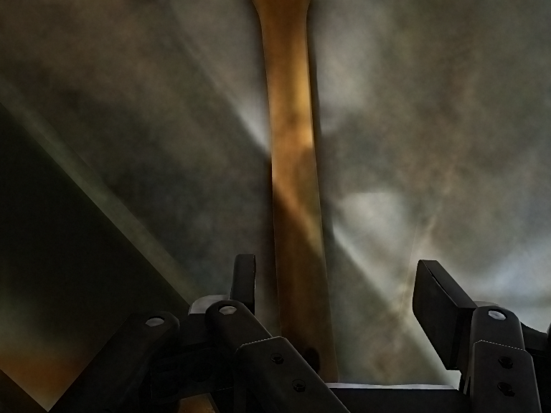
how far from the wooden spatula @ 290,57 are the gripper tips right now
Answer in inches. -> Around 4.5 in
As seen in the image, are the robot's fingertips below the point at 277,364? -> No
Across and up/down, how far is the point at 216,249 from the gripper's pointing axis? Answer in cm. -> 5.3 cm left, then 2.1 cm down
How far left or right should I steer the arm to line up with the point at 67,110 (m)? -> 0.126 m left
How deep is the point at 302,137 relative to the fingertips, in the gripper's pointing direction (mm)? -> Around 75 mm
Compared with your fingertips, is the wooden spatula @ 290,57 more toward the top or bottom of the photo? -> Top
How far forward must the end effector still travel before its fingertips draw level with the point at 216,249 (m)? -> Around 0.076 m
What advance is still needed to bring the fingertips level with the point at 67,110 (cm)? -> Around 7.9 cm
